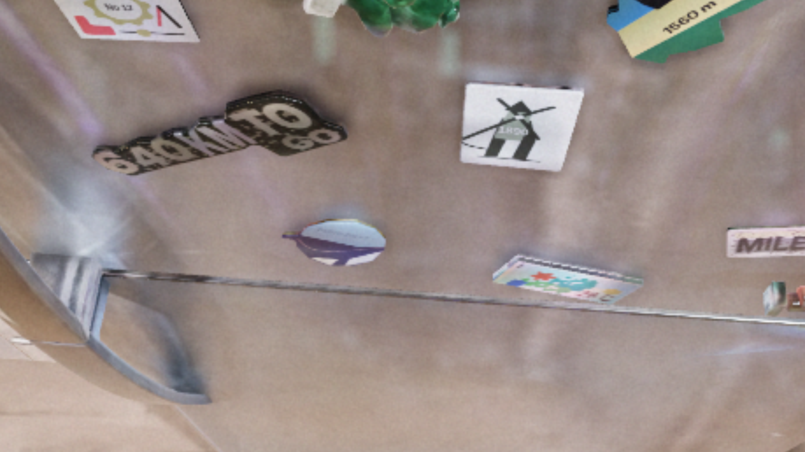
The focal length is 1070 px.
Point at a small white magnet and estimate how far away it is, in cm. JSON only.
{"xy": [104, 2], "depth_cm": 44.4}
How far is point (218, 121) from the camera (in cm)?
53.6
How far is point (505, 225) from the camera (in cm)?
64.7
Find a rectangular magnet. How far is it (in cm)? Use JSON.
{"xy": [798, 239], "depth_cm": 62.9}
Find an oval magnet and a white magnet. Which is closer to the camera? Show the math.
Oval magnet: pixel (355, 233), depth ≈ 66.9 cm
White magnet: pixel (527, 125), depth ≈ 51.7 cm
Compare the depths: 51.7 < 66.9
Closer to the camera: white magnet
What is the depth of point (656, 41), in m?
0.44
